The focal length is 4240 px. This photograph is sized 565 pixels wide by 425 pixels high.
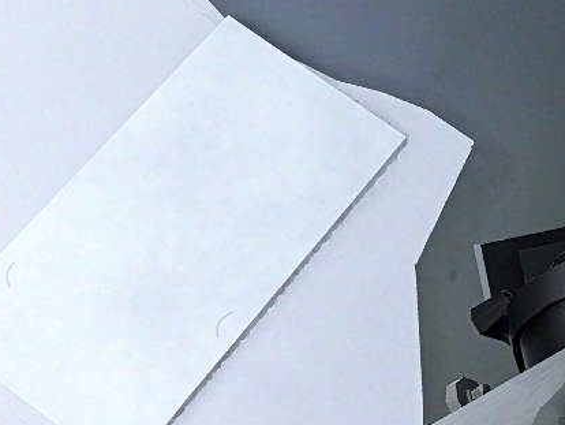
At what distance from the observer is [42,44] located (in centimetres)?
153.0

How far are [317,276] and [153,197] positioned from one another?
66 mm

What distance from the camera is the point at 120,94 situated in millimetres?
1518

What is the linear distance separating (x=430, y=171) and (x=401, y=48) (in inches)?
2.07

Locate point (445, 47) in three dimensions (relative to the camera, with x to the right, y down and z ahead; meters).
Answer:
(0.058, -0.059, 1.525)

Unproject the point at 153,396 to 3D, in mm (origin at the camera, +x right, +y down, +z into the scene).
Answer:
(-44, 63, 1461)

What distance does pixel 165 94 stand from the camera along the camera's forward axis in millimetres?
1516

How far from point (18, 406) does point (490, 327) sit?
1.039 ft

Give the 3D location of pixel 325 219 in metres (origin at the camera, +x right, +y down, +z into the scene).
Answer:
(0.015, 0.002, 1.489)

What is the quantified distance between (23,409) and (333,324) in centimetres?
11.1

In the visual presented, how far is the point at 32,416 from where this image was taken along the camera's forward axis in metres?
1.461

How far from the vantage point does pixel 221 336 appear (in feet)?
4.824

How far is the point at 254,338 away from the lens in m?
1.472

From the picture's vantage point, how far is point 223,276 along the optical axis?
4.859 ft

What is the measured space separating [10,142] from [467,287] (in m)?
0.172

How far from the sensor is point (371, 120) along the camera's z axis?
59.30 inches

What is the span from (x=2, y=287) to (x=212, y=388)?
84mm

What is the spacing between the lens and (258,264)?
1482mm
